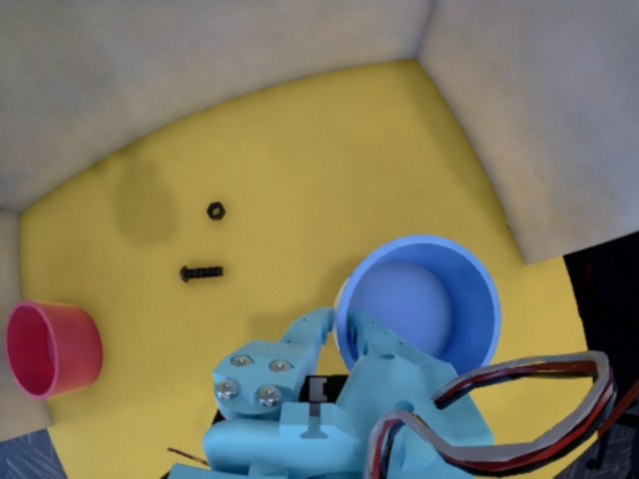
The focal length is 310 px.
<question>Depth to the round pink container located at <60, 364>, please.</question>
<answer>Looks like 151 mm.</answer>
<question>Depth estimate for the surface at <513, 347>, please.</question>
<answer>Close to 213 mm.</answer>
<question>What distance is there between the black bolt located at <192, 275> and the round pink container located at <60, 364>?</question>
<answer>I get 129 mm.</answer>
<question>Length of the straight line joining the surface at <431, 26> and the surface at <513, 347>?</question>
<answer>298 mm or so.</answer>
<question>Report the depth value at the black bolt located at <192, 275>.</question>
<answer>It's roughly 214 mm from the lens.</answer>
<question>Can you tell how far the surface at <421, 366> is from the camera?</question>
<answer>It's roughly 80 mm from the lens.</answer>
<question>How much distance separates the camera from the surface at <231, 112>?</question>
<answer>Approximately 257 mm.</answer>
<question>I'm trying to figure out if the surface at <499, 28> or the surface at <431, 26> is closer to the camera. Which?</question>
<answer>The surface at <499, 28> is in front.</answer>
